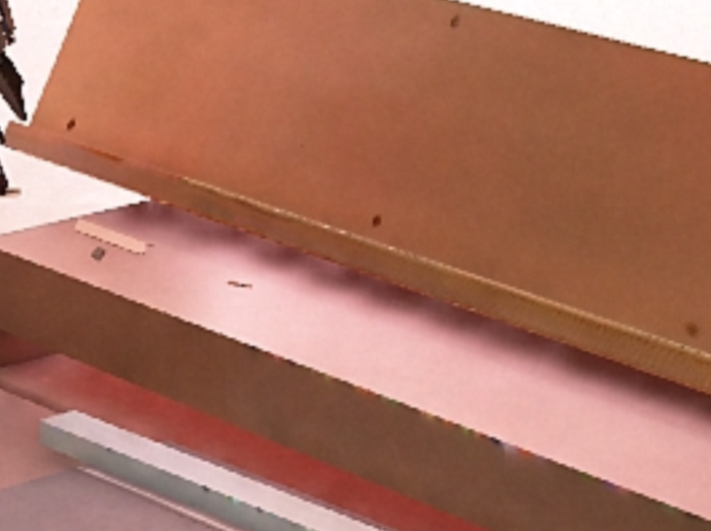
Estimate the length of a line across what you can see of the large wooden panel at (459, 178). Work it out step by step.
True size: about 21.0 cm
Edges: (420, 292), (517, 13)
Size in the image = sqrt((517 - 420)^2 + (292 - 13)^2) = 295 px
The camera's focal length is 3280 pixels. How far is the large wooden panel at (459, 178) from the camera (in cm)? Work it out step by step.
Depth = focal length * true size / size in the image = 3280 * 21.0 / 295 = 233.5 cm
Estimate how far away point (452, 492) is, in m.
2.08
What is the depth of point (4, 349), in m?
2.48
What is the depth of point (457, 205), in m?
2.27
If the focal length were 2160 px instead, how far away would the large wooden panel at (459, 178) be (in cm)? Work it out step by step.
Depth = focal length * true size / size in the image = 2160 * 21.0 / 295 = 153.8 cm
